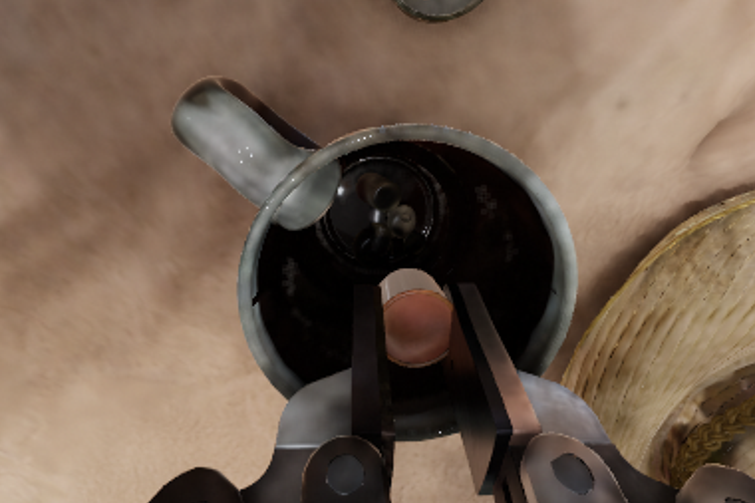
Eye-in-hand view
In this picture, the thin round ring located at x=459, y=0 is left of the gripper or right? My answer: right.
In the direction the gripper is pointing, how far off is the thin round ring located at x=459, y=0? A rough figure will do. That'd be 0.10 m.
